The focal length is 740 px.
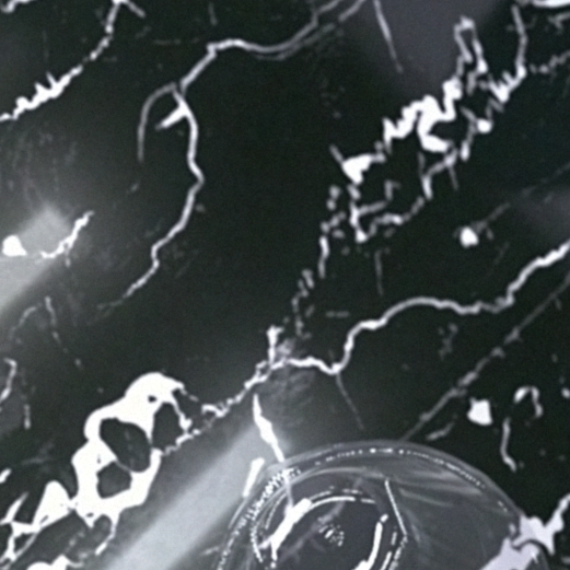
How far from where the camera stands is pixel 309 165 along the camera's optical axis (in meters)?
0.212

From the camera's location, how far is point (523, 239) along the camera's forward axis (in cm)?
21.5

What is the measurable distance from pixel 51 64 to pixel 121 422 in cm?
10.3

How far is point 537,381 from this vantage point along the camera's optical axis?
210mm

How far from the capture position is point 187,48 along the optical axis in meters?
0.213

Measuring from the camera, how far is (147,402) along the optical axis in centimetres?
19.9

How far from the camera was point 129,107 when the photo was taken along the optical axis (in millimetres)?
210

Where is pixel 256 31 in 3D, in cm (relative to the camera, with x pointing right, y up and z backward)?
(-0.9, 7.2, -21.6)

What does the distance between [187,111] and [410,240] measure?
73mm

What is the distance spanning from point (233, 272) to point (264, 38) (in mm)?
68

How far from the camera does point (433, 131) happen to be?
0.217m

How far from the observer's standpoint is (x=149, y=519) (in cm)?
19.5

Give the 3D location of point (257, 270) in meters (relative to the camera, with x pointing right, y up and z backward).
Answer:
(-0.008, 0.004, -0.207)

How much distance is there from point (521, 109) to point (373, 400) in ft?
0.307

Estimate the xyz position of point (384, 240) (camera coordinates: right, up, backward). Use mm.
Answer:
(28, 12, -211)

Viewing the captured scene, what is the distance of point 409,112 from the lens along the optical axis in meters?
0.217
